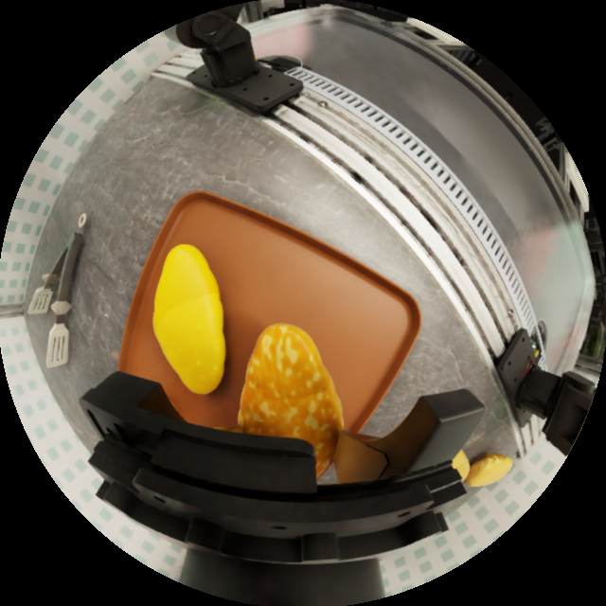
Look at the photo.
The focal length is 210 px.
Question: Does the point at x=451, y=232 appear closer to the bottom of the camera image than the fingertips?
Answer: no

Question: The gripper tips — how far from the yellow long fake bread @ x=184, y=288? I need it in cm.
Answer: 13.4 centimetres

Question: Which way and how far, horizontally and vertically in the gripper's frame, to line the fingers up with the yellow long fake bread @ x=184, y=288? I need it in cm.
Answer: left: 8.2 centimetres / up: 9.8 centimetres

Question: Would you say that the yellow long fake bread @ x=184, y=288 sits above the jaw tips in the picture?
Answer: yes

